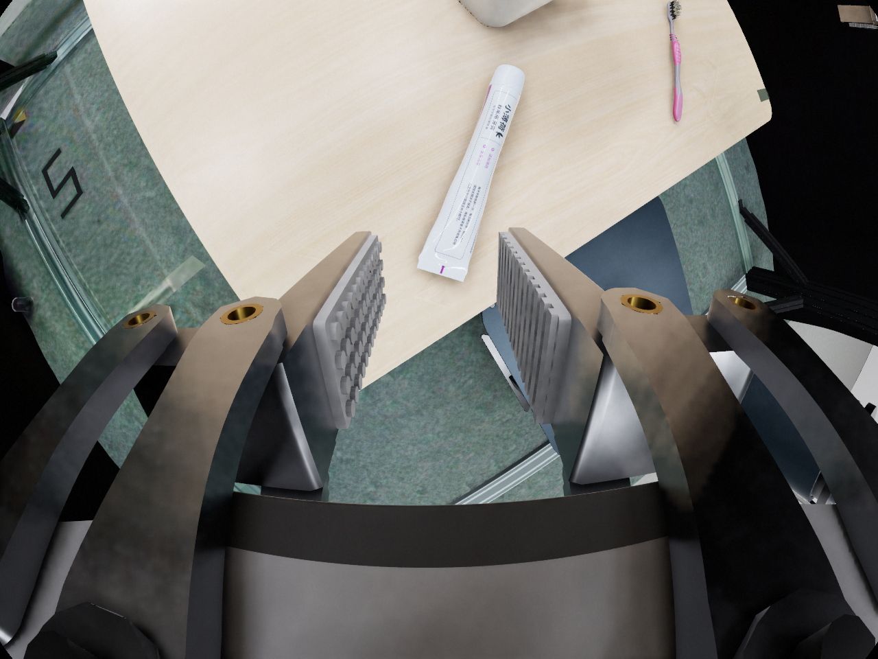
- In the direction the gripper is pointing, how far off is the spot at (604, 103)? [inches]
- 11.2 in
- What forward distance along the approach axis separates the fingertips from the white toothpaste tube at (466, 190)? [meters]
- 0.203 m
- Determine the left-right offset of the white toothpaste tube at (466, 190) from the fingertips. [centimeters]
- Right 2.2 cm
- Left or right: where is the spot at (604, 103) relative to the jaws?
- Right
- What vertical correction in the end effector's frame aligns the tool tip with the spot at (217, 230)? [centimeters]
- Down 1.9 cm
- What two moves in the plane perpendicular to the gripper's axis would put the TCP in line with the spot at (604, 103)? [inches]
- Right 6.8 in; up 3.7 in
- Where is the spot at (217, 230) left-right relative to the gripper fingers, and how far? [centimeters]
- Left 18.8 cm
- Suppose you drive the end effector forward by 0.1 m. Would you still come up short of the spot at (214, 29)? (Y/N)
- Y
